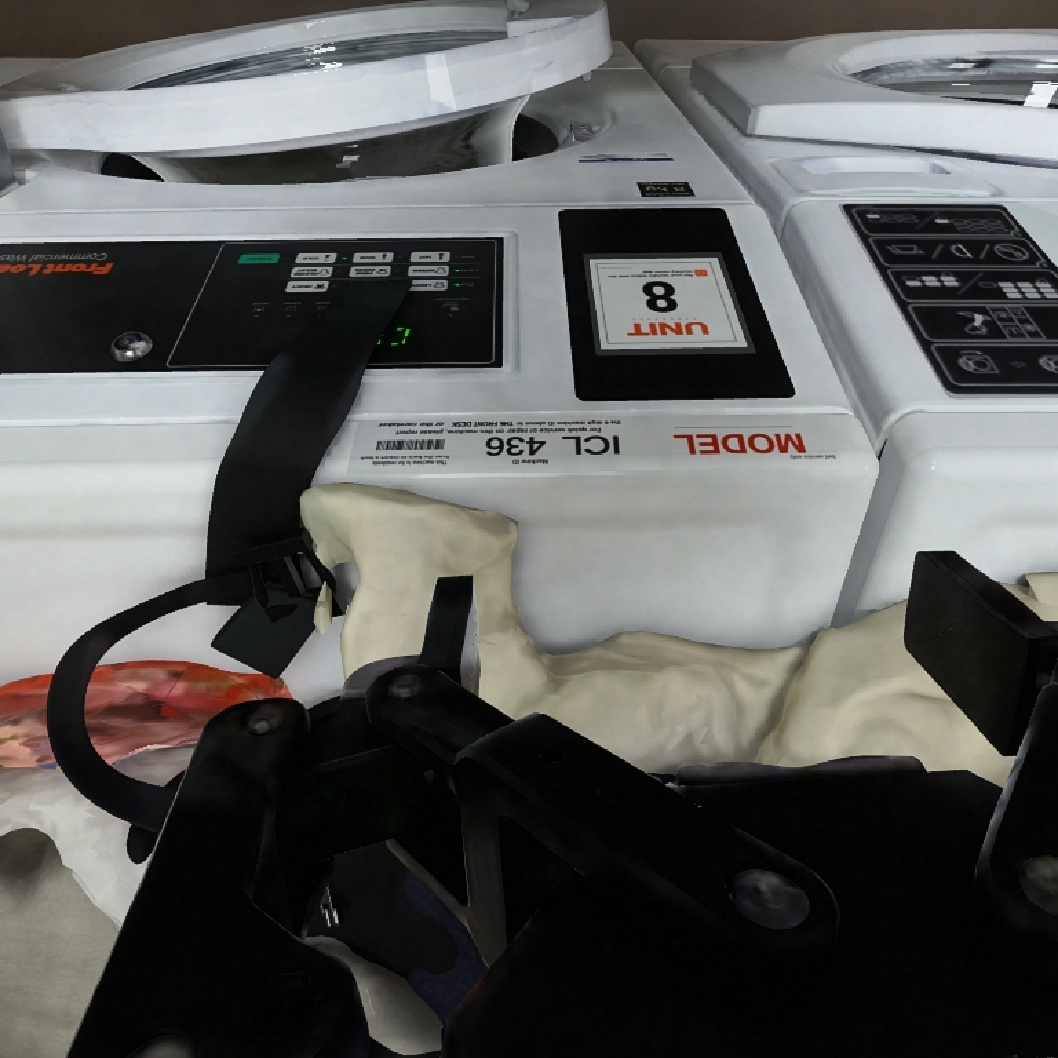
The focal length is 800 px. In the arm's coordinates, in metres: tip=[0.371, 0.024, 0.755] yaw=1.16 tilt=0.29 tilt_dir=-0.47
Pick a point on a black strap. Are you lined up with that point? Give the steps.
Black strap: pixel (292, 411)
Where the gripper would land: (552, 80)
Gap right in the picture ~ -0.141 m
Gap up in the picture ~ -0.066 m
Picture right, in the arm's axes = (cos(yaw), sin(yaw)) = (cos(1.16), sin(1.16)) = (0.399, 0.917)
Picture up, in the arm's axes = (-sin(yaw), cos(yaw)) = (-0.917, 0.399)
Move = gap right * picture right + gap up * picture up = -0.141 * (0.399, 0.917) + (-0.066) * (-0.917, 0.399) = (0.004, -0.156) m
Goal = tip + move = (0.371, 0.024) + (0.004, -0.156) = (0.375, -0.132) m
Distance to move = sqrt(0.004**2 + (-0.156)**2) = 0.156 m
Lined up (within 0.02 m)? 0.156 >= 0.02, so no
